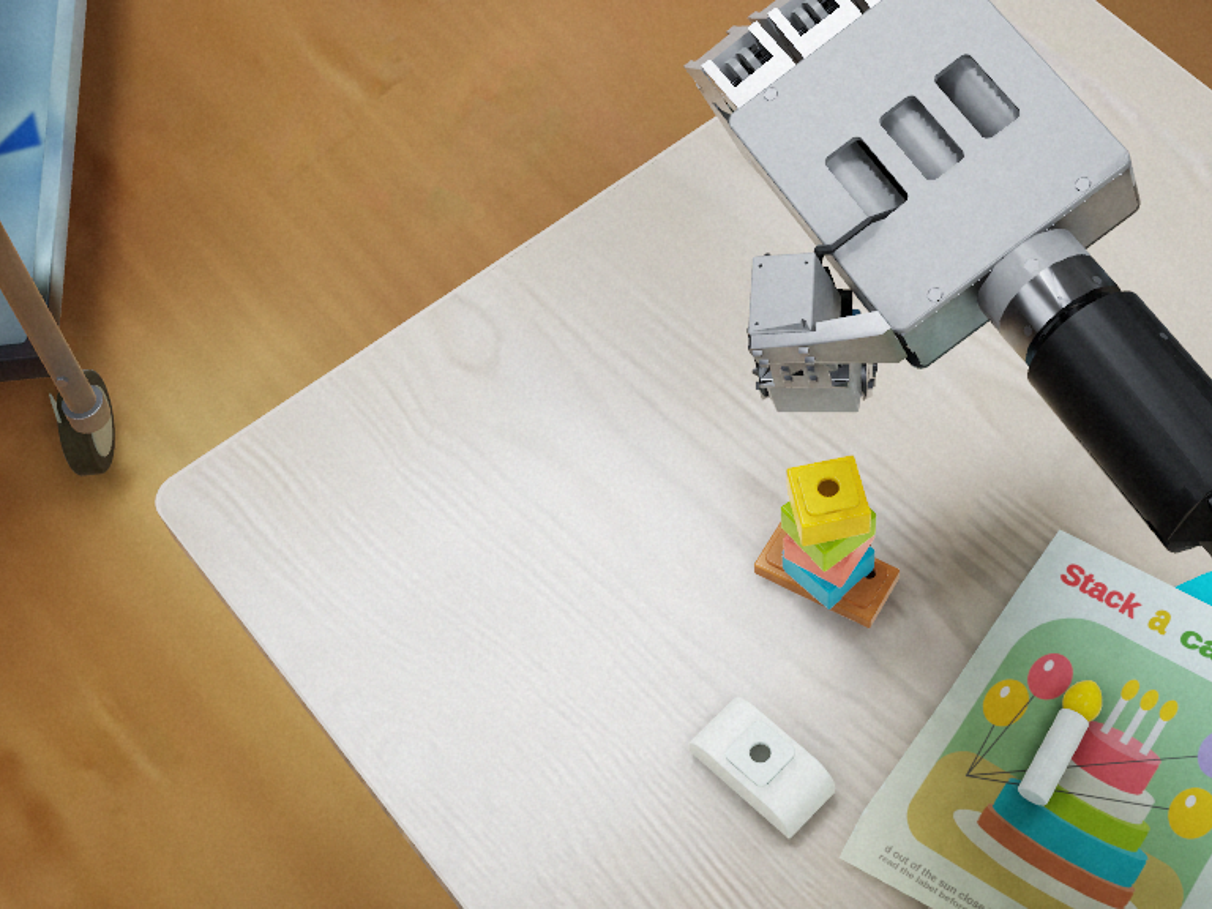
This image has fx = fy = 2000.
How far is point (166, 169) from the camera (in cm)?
211.0
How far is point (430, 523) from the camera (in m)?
1.012
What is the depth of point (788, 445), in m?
1.021
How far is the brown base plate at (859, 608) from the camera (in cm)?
98.5
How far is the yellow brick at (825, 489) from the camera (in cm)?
90.0
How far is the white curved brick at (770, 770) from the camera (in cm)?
90.6
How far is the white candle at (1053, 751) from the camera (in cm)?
93.3
